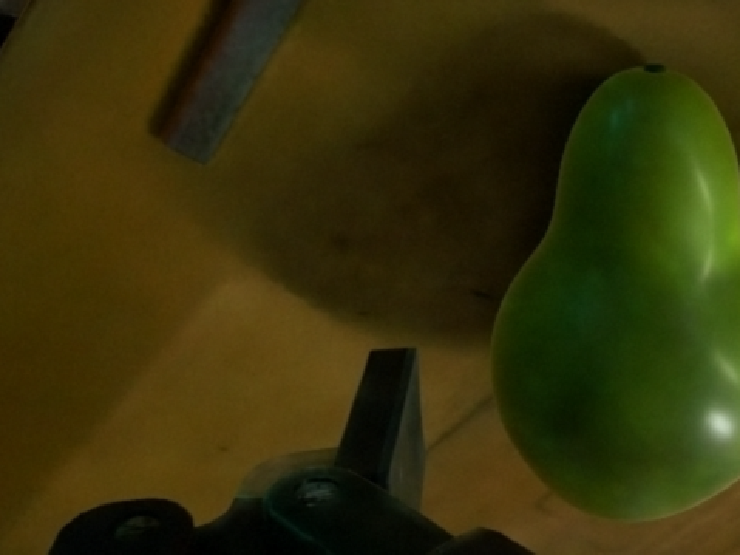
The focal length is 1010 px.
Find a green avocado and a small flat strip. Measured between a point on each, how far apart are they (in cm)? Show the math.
Green avocado: pixel (669, 337), depth ≈ 18.9 cm
Small flat strip: pixel (235, 54), depth ≈ 20.3 cm
Difference in the image plane ≈ 10.1 cm
Depth difference = 20.3 − 18.9 = 1.4 cm
Distance = √(difference in the image plane² + depth difference²) = √(10.1² + 1.4²) = 10.2 cm
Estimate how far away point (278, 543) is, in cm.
10.6
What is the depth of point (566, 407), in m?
0.194
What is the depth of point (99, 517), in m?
0.107
